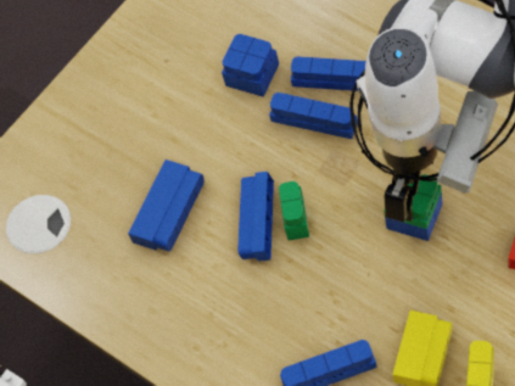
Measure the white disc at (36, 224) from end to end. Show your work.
Physical size ≈ 8.9 cm
Endpoints: (7, 224), (67, 224)
Size in the image = 67 - 7 = 60 px
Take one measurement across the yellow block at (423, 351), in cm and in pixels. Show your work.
Physical size ≈ 6.1 cm
Endpoints: (400, 345), (445, 357)
Size in the image = sqrt((445 - 400)^2 + (357 - 345)^2) = 47 px
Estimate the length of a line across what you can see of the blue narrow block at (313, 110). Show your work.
Physical size ≈ 4.7 cm
Endpoints: (309, 130), (316, 100)
Size in the image = sqrt((316 - 309)^2 + (130 - 100)^2) = 31 px
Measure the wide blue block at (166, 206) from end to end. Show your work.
Physical size ≈ 13.1 cm
Endpoints: (147, 247), (187, 165)
Size in the image = sqrt((187 - 147)^2 + (247 - 165)^2) = 91 px
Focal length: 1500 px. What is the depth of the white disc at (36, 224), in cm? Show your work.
Depth = focal length * physical size / size in the image = 1500 * 8.9 / 60 = 222.5 cm
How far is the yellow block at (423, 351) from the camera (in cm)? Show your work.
Depth = focal length * physical size / size in the image = 1500 * 6.1 / 47 = 194.7 cm
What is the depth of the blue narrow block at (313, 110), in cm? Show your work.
Depth = focal length * physical size / size in the image = 1500 * 4.7 / 31 = 227.4 cm
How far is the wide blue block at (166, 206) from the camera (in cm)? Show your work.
Depth = focal length * physical size / size in the image = 1500 * 13.1 / 91 = 215.9 cm
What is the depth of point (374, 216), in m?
2.121
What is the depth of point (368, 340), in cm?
202.8
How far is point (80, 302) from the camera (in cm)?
208.5
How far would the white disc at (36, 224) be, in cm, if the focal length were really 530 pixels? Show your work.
Depth = focal length * physical size / size in the image = 530 * 8.9 / 60 = 78.6 cm
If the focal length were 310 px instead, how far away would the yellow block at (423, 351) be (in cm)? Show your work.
Depth = focal length * physical size / size in the image = 310 * 6.1 / 47 = 40.2 cm
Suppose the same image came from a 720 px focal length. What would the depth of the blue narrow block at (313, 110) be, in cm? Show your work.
Depth = focal length * physical size / size in the image = 720 * 4.7 / 31 = 109.2 cm
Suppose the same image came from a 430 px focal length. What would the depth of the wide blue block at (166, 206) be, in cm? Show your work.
Depth = focal length * physical size / size in the image = 430 * 13.1 / 91 = 61.9 cm
